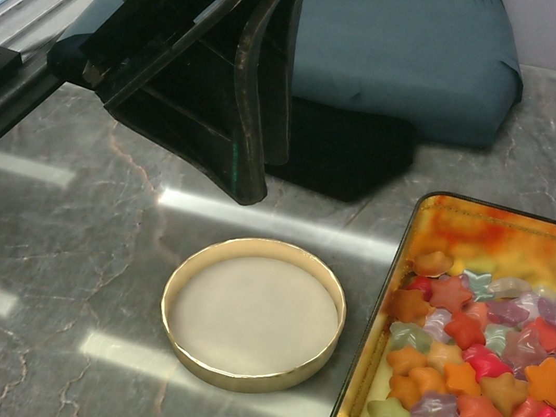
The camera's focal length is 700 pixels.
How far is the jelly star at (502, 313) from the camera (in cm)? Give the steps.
Actual span ≈ 2.0 cm
Edges: (486, 313), (529, 313)
Span in the image = 529 − 486 = 43 px
Distance from the camera = focal length × actual span / span in the image = 700 × 2.0 / 43 = 32.6 cm
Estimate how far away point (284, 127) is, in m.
0.338
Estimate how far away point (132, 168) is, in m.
0.424
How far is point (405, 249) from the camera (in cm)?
33.4
